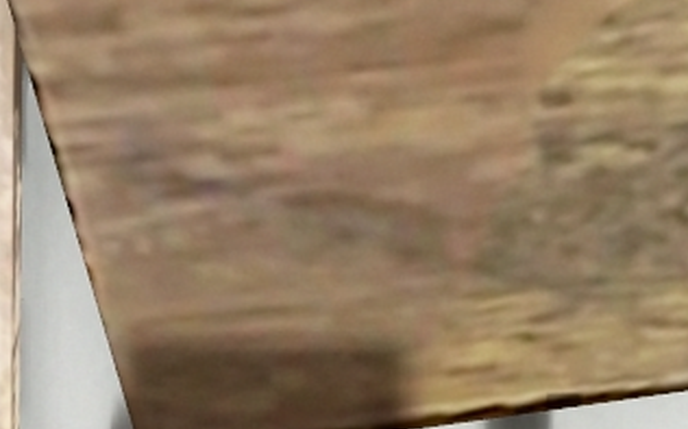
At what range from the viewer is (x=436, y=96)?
195 mm

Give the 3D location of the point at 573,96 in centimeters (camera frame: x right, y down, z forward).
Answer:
(2.3, -1.2, 19.5)

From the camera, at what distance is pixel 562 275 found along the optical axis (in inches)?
8.00

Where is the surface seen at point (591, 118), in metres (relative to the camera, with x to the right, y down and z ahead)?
(0.025, -0.010, 0.196)

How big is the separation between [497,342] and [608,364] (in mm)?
12

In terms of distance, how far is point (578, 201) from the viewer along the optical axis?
0.200 m

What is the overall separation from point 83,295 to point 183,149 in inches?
1.61

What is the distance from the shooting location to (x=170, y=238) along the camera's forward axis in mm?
202

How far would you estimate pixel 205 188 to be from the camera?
200 millimetres

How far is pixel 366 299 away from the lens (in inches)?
8.07

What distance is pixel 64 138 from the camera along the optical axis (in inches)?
7.78

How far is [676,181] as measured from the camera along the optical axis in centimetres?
19.8

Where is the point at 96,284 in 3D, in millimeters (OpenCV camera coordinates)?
(-26, 7, 205)

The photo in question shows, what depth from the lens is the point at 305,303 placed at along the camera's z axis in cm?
20.5
